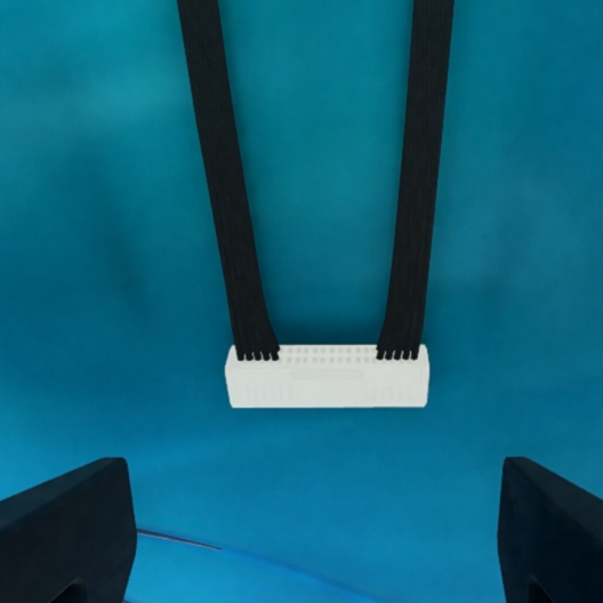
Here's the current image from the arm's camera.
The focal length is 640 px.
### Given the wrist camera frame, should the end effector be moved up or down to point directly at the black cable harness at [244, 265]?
up

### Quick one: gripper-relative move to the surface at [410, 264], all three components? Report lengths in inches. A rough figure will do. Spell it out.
zero inches to the right, one inch up, zero inches forward

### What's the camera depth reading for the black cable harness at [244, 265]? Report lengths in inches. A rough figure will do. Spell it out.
three inches

